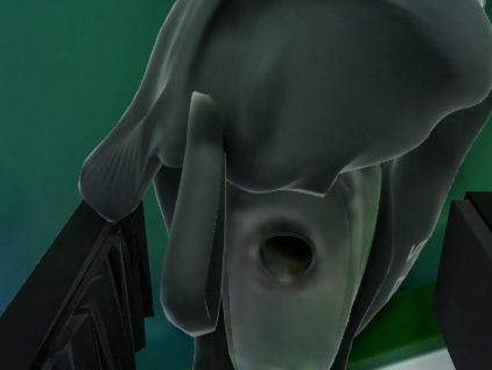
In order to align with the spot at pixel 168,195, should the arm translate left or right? left
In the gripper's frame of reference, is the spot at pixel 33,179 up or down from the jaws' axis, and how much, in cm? down 4.0cm
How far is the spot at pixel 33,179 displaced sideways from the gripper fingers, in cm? left 10.4cm
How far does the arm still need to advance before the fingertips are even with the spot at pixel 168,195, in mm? approx. 20mm
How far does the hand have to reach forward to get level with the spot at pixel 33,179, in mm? approx. 102mm
